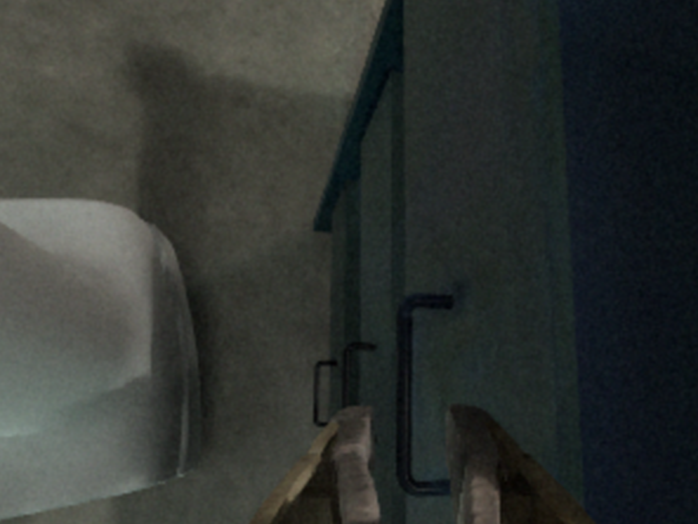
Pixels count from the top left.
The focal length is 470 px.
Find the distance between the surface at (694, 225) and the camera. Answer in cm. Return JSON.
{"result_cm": 34.6}
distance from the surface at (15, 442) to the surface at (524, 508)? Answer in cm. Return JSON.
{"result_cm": 55.1}
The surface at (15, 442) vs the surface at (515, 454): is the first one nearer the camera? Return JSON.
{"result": false}
